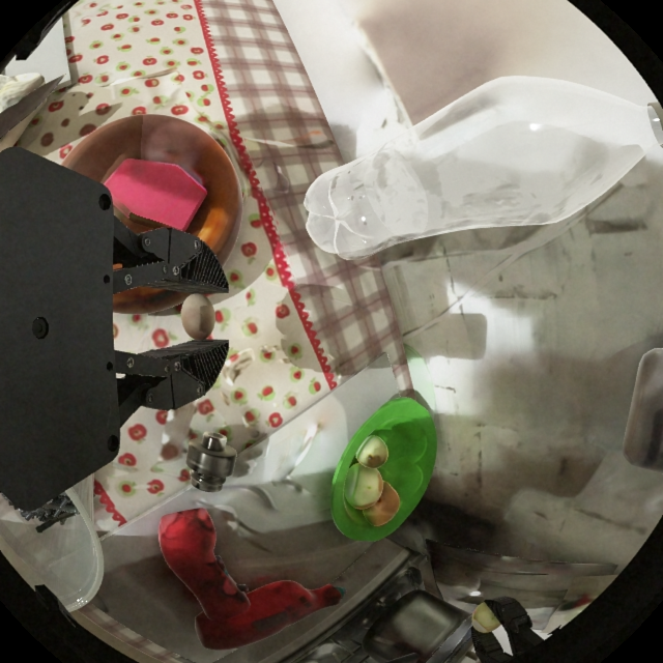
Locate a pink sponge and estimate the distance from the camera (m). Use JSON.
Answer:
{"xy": [145, 194], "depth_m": 0.184}

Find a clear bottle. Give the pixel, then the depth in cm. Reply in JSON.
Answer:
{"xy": [515, 124], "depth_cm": 11.3}

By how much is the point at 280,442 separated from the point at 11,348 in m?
0.28

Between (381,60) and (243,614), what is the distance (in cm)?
63.6

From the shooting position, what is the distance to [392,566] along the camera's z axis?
1.293 feet

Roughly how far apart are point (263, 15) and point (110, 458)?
1.871 feet

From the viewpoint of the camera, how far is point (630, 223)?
0.464ft

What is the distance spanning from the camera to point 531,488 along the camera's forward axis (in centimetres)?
34.6

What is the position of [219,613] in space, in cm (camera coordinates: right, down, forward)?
(-11.7, 29.4, 18.9)

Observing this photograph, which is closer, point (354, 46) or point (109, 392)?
point (109, 392)

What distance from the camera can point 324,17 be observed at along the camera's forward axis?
0.24 metres

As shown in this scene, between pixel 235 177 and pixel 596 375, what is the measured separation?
15.99 inches

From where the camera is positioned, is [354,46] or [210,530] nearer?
[210,530]

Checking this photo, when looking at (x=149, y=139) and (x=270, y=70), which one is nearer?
(x=149, y=139)

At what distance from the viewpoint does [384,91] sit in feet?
0.84

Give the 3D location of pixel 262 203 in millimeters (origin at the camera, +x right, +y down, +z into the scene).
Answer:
(-73, -136, 286)

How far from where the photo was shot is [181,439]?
0.24m

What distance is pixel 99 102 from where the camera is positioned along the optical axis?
0.16 m

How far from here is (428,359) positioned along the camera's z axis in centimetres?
39.8
